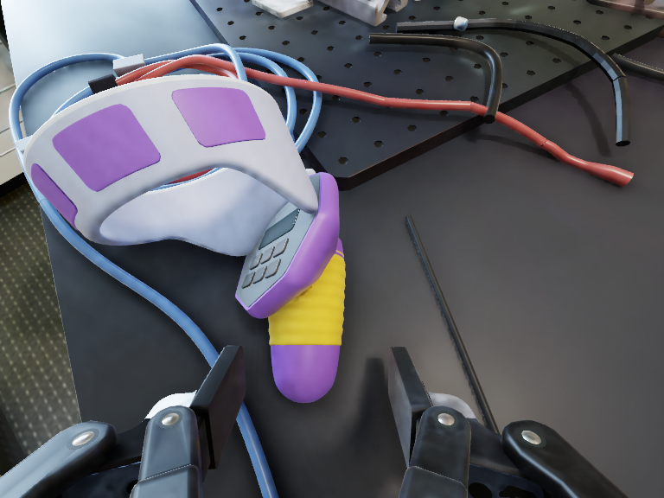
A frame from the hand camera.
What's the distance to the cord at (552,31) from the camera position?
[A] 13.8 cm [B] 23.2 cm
[B]
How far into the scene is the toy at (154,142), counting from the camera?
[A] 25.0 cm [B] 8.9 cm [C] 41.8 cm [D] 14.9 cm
[B]
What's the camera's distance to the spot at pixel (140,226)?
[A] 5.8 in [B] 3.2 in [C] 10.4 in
[A]
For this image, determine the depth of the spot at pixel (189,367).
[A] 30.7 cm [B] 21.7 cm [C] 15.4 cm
[C]
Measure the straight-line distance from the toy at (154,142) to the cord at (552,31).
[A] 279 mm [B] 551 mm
[A]
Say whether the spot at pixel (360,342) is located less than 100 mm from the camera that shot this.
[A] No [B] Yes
[A]
